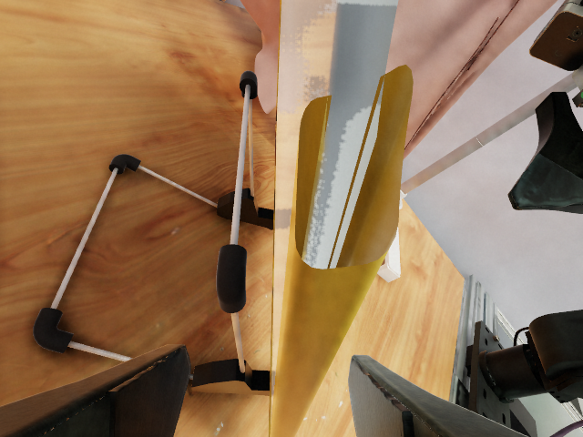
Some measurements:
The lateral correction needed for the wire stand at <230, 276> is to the left.
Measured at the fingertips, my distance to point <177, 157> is 11.1 in.
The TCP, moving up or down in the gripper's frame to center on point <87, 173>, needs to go 0.8 in down.
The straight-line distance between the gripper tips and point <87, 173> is 9.4 in.
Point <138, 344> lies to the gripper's left.
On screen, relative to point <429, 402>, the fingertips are higher.
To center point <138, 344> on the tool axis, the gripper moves 3.8 in left and 4.1 in down.
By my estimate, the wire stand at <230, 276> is 4.9 in from the camera.
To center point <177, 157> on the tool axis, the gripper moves 4.3 in left and 1.3 in down.
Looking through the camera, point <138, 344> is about 8.8 in away.
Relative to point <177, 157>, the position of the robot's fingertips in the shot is lower.
